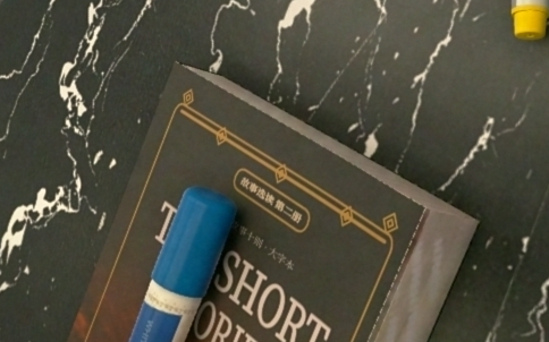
[request] Which one's nearer, the point at (69, 67) or the large blue cap at (183, 264)?
[reply] the large blue cap at (183, 264)
[request] Depth reading at the point at (362, 52)?
[reply] 38.8 cm
[request] Now determine: the point at (115, 148) or the point at (252, 262), which is farther from the camera?
[reply] the point at (115, 148)
[request] What's the spatial distance between the large blue cap at (183, 264) and the point at (69, 67)?
[reply] 17.6 cm
